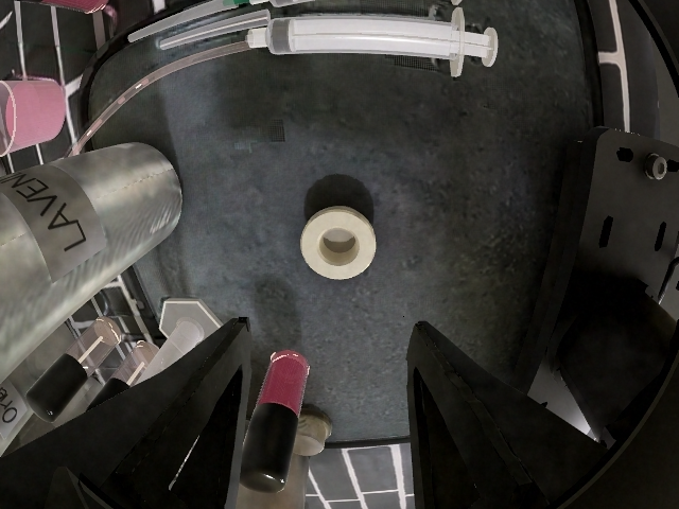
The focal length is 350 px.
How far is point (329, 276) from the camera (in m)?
0.164
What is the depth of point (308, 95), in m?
0.150
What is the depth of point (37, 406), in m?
0.136
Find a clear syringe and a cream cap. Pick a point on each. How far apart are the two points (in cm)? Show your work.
Clear syringe: at (389, 36), depth ≈ 12.2 cm
Cream cap: at (327, 250), depth ≈ 16.8 cm
Offset in the image plane ≈ 9.1 cm
Depth offset = 16.8 − 12.2 = 4.6 cm
Total distance = √(offset in the image plane² + depth offset²) = √(9.1² + 4.6²) = 10.2 cm
